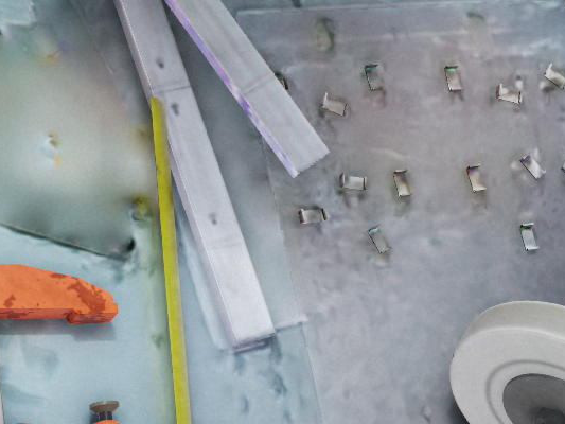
**From the camera, how far is the long yellow strip seen at (x=160, y=154)? Round it.**
1.5 meters

**Report the depth value at pixel (x=155, y=62). Round it.**
1.5 meters

**The metal profile seen at (x=276, y=103) is how far from the camera? Round it.**
1.5 meters

**Checking: how far is pixel (x=215, y=56) from my camera right now? Round it.**
1.5 meters

**How far does pixel (x=347, y=338) lie from the point of view of this shot? Round it.**
1.5 meters

**Estimate, in the real 3D scene, the distance from pixel (x=517, y=205) to pixel (x=215, y=56). Round it.**
0.2 meters

